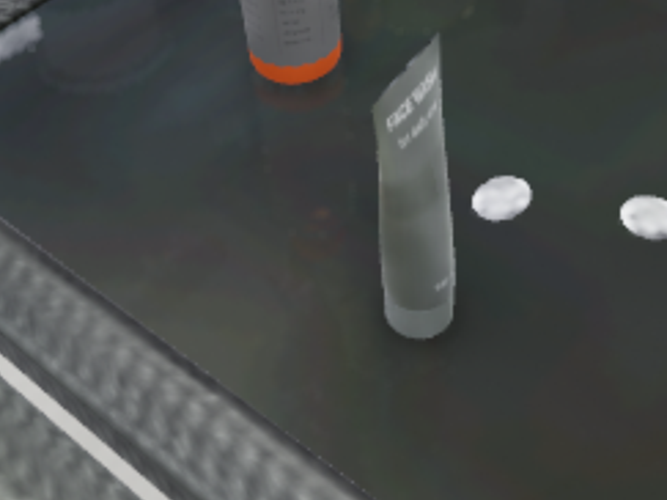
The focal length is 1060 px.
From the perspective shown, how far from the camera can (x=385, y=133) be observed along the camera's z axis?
419mm

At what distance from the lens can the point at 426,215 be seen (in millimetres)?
463

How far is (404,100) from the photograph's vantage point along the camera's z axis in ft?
1.385

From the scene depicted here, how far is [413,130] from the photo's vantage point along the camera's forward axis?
1.419 ft

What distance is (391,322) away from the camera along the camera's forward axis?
0.531 metres

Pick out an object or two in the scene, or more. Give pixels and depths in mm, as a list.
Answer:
- grey tube [421,155]: 442 mm
- grey drink bottle [303,42]: 630 mm

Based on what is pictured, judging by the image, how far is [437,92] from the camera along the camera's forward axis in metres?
0.444

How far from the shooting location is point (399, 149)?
0.430 meters

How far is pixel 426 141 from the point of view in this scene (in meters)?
0.443
